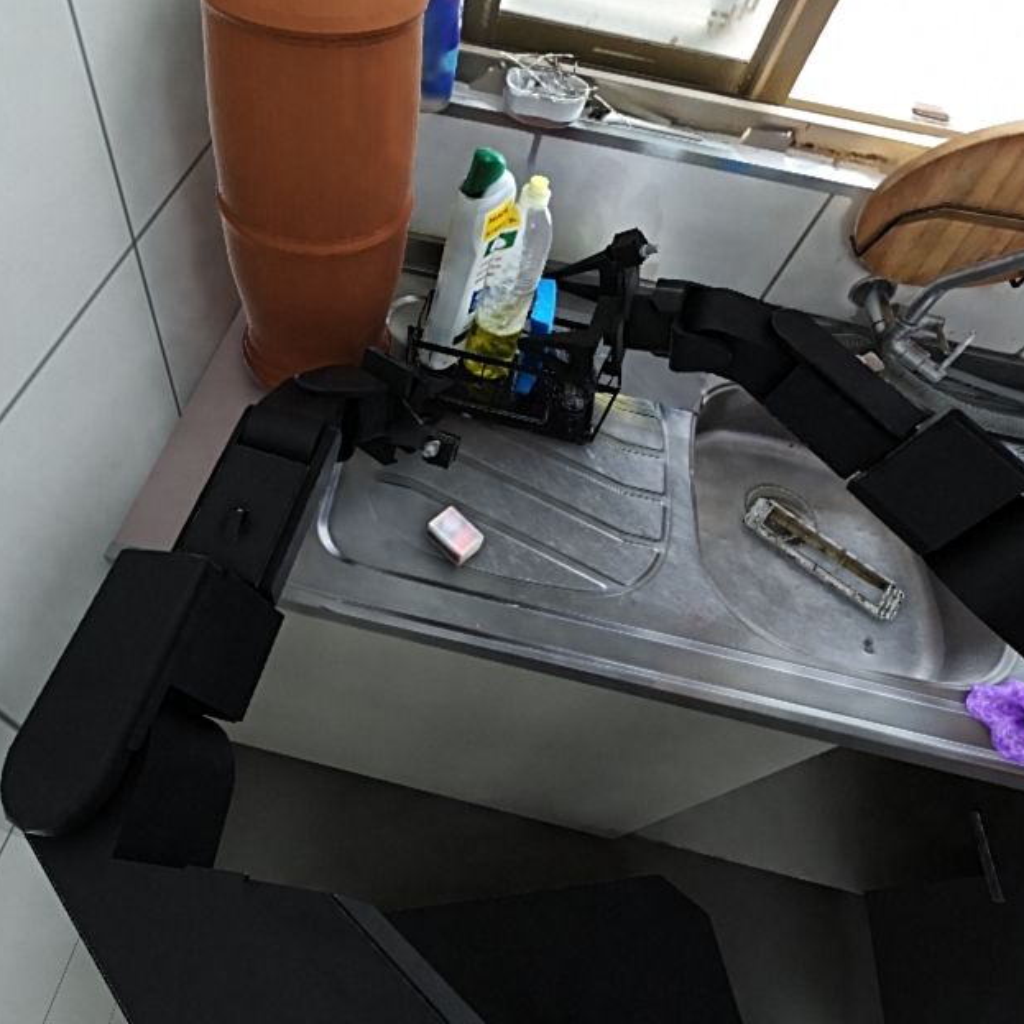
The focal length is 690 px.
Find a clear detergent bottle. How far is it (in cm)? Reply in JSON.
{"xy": [508, 260], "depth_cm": 66.4}
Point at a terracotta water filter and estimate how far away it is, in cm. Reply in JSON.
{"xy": [318, 120], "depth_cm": 52.6}
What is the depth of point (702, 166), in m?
0.79
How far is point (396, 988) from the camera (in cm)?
28.6
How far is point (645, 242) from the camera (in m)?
0.63
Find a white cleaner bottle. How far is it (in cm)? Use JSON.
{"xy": [465, 276], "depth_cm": 68.9}
